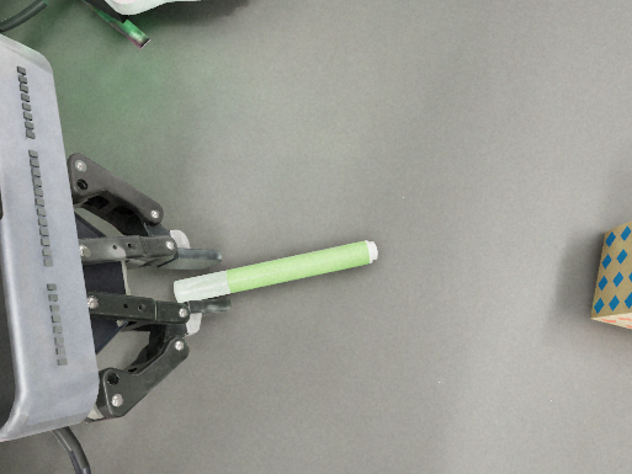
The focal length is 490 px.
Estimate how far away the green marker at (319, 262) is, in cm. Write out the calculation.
Physical size ≈ 9.7 cm
Edges: (228, 282), (376, 250)
Size in pixels = sqrt((376 - 228)^2 + (282 - 250)^2) = 151 px
Depth = focal length * physical size / size in pixels = 490 * 9.7 / 151 = 31.5 cm
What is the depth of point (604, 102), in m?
0.334
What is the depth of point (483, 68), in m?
0.342
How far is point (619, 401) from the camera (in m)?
0.303
